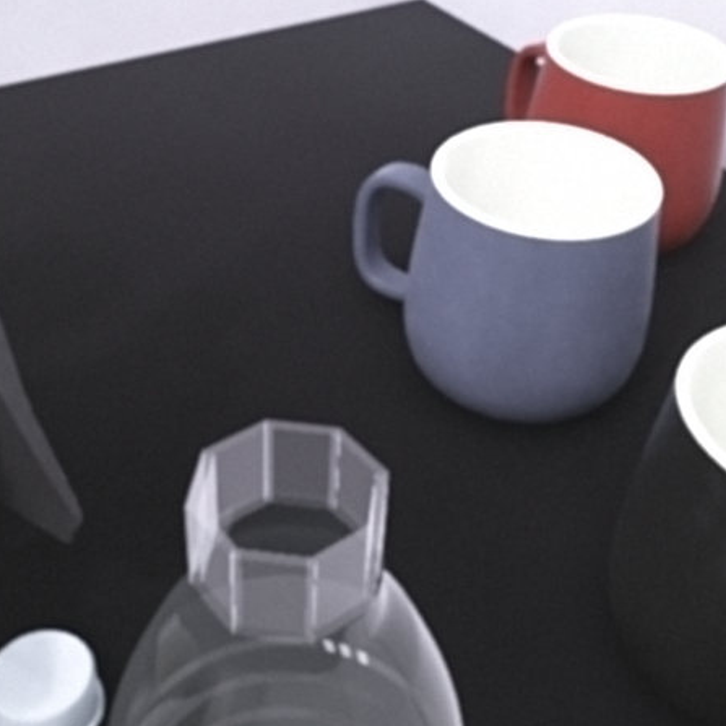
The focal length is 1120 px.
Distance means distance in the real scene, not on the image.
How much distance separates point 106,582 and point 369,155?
30.3 cm

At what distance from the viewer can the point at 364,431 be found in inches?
16.67

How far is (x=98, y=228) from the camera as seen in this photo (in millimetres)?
522

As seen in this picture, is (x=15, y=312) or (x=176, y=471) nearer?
(x=176, y=471)

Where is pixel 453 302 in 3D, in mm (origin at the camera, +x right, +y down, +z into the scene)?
(32, -22, 399)

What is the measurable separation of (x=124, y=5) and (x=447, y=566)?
16.92 inches

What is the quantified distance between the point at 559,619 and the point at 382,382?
124 mm

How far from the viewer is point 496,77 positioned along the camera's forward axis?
0.67 m

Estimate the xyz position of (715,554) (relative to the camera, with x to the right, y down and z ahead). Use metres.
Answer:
(0.090, 0.049, 0.294)

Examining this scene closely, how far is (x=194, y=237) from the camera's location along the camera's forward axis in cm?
52.0

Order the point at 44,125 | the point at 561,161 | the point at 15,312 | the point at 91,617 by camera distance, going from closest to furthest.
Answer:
the point at 91,617 → the point at 561,161 → the point at 15,312 → the point at 44,125

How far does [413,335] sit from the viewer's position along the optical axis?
0.43 m

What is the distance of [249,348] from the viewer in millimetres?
458

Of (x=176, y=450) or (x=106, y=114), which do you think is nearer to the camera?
(x=176, y=450)

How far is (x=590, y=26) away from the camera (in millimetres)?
520

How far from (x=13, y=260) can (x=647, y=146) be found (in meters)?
0.28

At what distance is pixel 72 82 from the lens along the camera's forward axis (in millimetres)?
642
